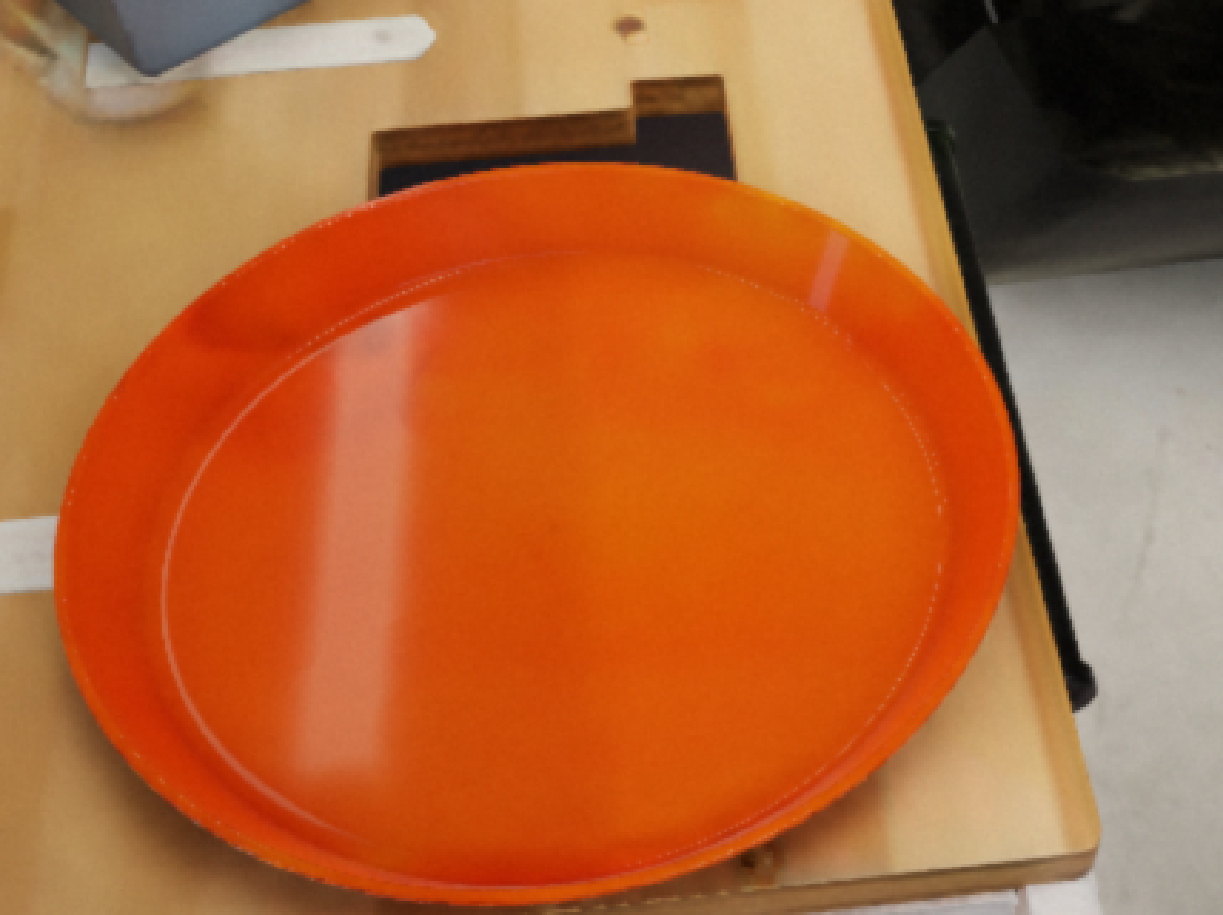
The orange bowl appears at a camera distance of 365 millimetres.
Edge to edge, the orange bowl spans 185 millimetres.
